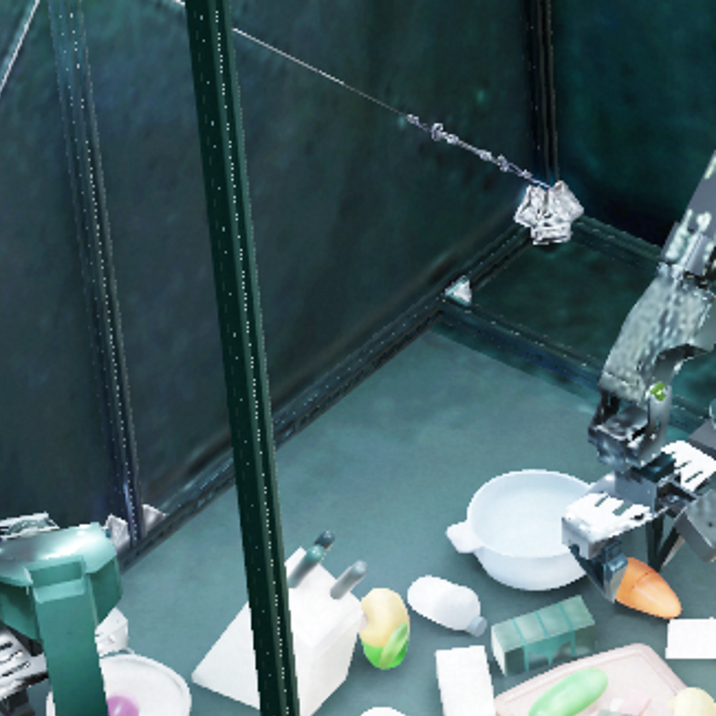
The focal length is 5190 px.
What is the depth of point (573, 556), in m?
4.47
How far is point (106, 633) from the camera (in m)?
4.37
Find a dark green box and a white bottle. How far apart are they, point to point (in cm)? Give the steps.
Dark green box: at (518, 646), depth ~ 446.5 cm
White bottle: at (463, 602), depth ~ 451.1 cm
Offset across the image ~ 5.7 cm
Depth offset = 451.1 - 446.5 = 4.6 cm
Distance = sqrt(offset across the image**2 + depth offset**2) = sqrt(5.7**2 + 4.6**2) = 7.3 cm
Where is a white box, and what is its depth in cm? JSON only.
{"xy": [459, 664], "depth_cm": 445.4}
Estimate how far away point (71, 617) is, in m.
3.94
